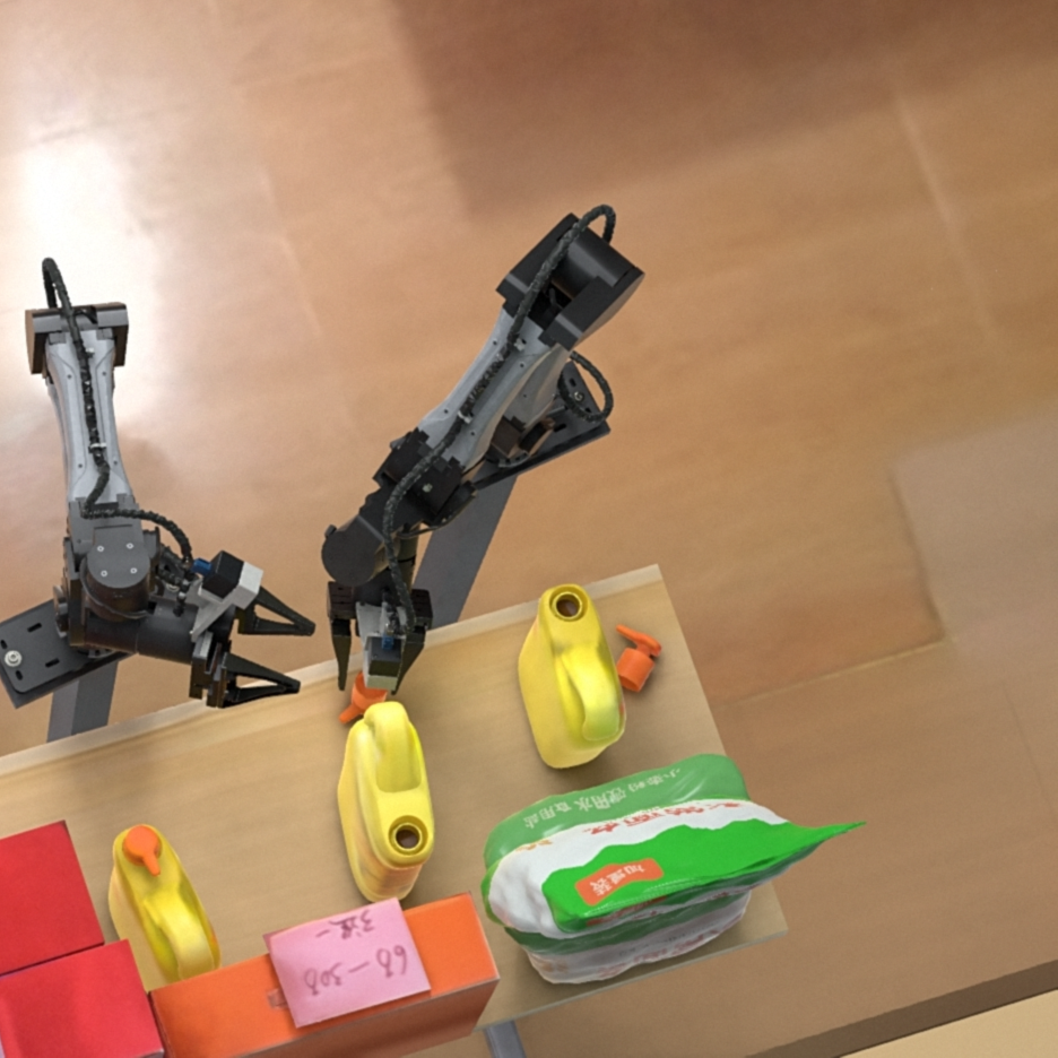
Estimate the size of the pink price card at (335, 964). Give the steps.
Physical size ~ 13.1 cm
Endpoints: (280, 981), (413, 942)
Size in the image = sqrt((413 - 280)**2 + (981 - 942)**2) = 139 px
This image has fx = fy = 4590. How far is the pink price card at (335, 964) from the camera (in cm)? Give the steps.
Distance = focal length * physical size / size in the image = 4590 * 13.1 / 139 = 432.6 cm
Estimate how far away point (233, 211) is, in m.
5.442
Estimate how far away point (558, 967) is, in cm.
440.2
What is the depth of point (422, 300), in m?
5.430
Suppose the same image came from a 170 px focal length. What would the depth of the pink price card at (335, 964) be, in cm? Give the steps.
Distance = focal length * physical size / size in the image = 170 * 13.1 / 139 = 16.0 cm
